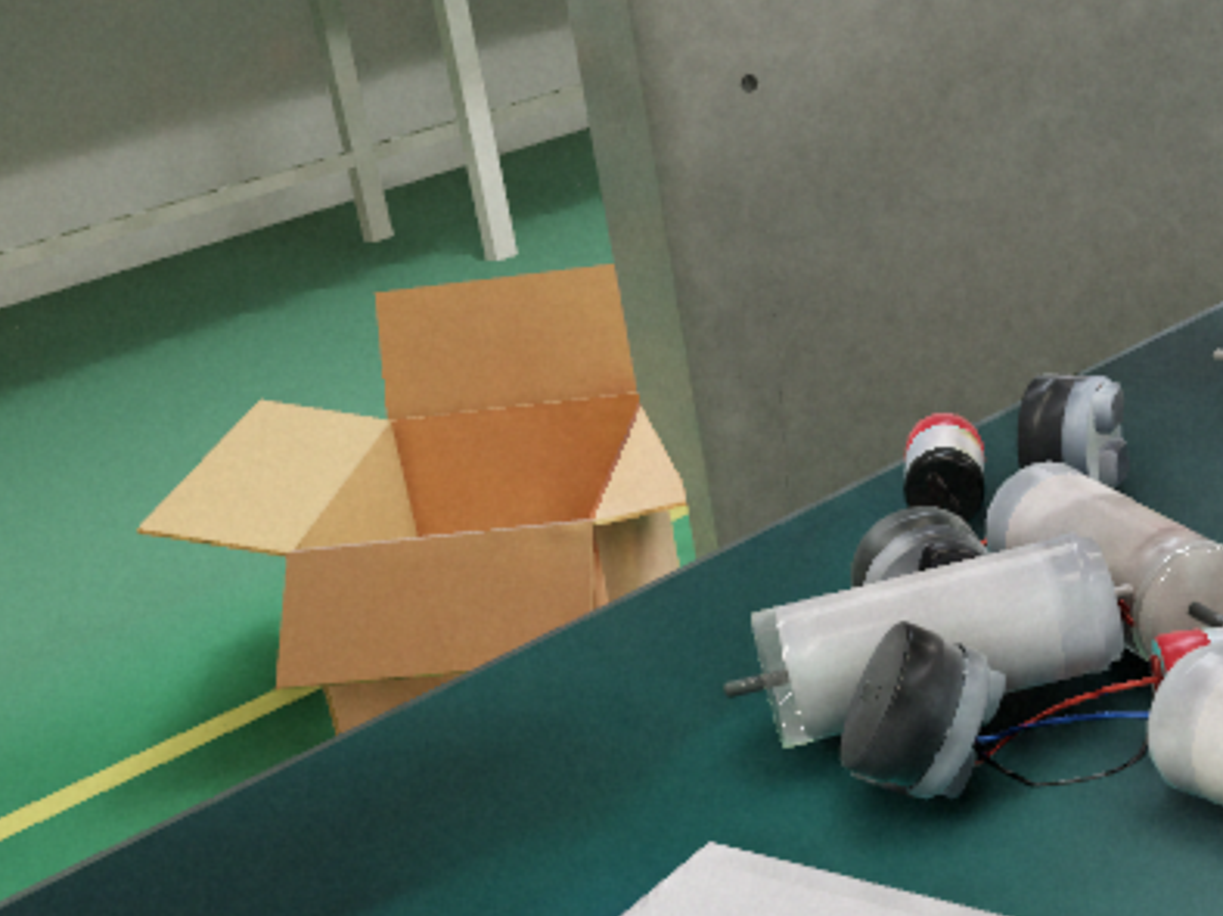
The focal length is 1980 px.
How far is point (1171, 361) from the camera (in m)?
0.427
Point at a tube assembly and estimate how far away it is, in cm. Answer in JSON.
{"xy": [811, 675], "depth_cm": 28.0}
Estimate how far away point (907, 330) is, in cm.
50.3
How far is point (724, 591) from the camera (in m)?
0.350
